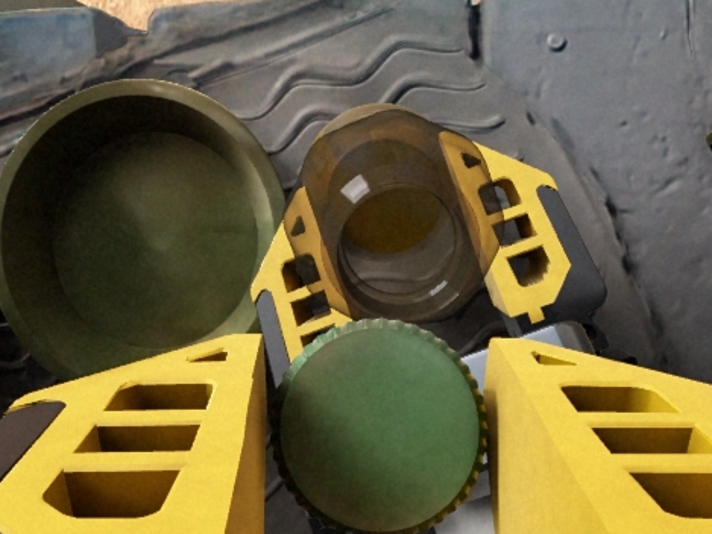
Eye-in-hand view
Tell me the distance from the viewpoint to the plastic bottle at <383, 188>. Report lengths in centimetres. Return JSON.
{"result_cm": 16.7}
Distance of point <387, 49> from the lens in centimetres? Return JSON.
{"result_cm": 37.4}
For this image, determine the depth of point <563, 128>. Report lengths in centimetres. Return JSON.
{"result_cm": 36.6}
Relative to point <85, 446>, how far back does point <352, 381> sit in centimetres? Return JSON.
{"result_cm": 3.1}
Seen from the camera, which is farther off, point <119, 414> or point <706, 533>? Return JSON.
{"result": "point <119, 414>"}
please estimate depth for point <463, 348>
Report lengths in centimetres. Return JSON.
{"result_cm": 37.5}
